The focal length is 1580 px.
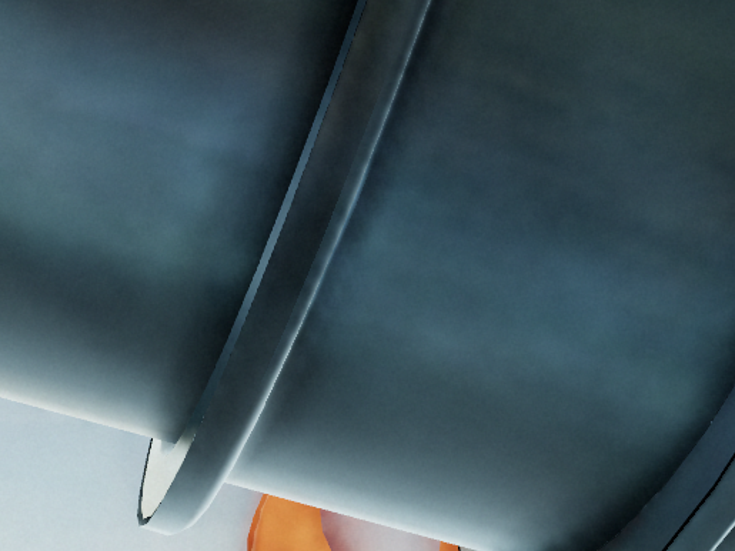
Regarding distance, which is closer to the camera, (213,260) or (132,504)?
(213,260)

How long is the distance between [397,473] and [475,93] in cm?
2.6

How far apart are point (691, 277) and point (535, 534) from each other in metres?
0.023

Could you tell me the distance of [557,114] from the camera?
78mm

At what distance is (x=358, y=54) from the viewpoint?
0.238ft

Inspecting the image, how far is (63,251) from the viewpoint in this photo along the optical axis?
8.4cm

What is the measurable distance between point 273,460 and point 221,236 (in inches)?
0.71

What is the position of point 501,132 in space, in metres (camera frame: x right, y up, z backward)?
(0.007, 0.007, -0.078)

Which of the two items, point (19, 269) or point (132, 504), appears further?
point (132, 504)

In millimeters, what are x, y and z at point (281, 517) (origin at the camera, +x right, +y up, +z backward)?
(-10, -27, -177)

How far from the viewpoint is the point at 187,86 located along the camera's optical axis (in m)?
0.078

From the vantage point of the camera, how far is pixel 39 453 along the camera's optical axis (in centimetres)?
17.7

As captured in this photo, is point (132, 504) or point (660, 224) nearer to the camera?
point (660, 224)

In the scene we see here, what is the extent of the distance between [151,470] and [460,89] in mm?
47

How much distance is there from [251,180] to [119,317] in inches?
0.49

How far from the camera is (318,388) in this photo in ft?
0.286

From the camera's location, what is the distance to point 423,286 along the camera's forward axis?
0.269ft

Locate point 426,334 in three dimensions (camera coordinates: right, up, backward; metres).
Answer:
(0.003, -0.003, -0.084)

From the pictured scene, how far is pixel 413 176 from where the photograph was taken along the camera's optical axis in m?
0.079

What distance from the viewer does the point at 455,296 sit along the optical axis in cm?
8.2
